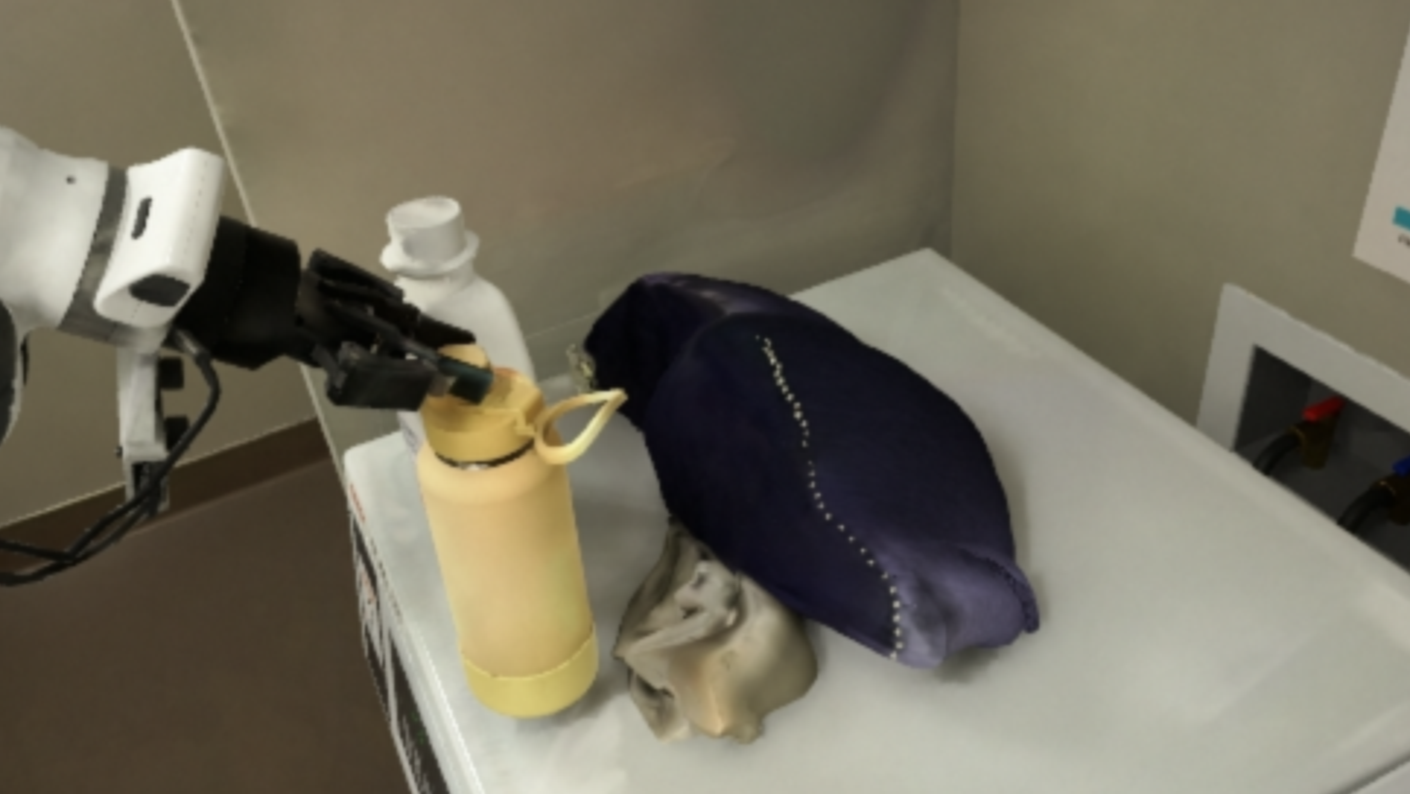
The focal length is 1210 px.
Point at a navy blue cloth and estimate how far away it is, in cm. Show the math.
Position in the image: (798, 442)
Edge pixels: (748, 577), (888, 353)
Size in pixels = sqrt((888 - 748)**2 + (577 - 353)**2) = 264 px
Actual size ~ 19.9 cm
Depth = focal length * actual size / size in pixels = 1210 * 19.9 / 264 = 91.2 cm
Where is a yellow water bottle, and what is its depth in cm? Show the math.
Position in the image: (544, 626)
Edge pixels: (444, 586), (580, 561)
Size in pixels = sqrt((580 - 444)**2 + (586 - 561)**2) = 138 px
Actual size ~ 8.8 cm
Depth = focal length * actual size / size in pixels = 1210 * 8.8 / 138 = 77.2 cm
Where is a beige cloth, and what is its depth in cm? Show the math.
Position in the image: (678, 678)
Edge pixels: (645, 722), (755, 583)
Size in pixels = sqrt((755 - 645)**2 + (722 - 583)**2) = 177 px
Actual size ~ 12.4 cm
Depth = focal length * actual size / size in pixels = 1210 * 12.4 / 177 = 84.8 cm
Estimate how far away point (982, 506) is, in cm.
85.8
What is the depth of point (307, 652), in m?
2.52
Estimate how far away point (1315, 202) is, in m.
0.98
